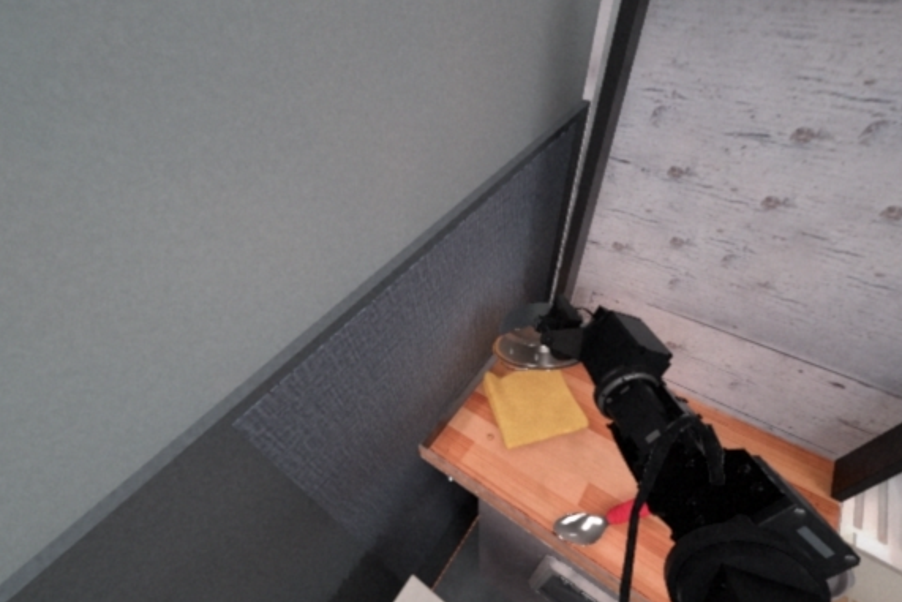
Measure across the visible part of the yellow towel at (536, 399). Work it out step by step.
Physical size: about 10.7 cm
Endpoints: (493, 412), (570, 390)
Apparent size = sqrt((570 - 493)^2 + (412 - 390)^2) = 80 px
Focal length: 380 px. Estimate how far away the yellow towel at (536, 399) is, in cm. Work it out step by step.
Depth = focal length * physical size / apparent size = 380 * 10.7 / 80 = 50.8 cm
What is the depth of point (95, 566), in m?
0.19
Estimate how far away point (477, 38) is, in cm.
26.6
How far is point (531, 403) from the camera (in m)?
0.50
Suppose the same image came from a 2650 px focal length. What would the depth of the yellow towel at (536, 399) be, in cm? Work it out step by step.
Depth = focal length * physical size / apparent size = 2650 * 10.7 / 80 = 354.4 cm
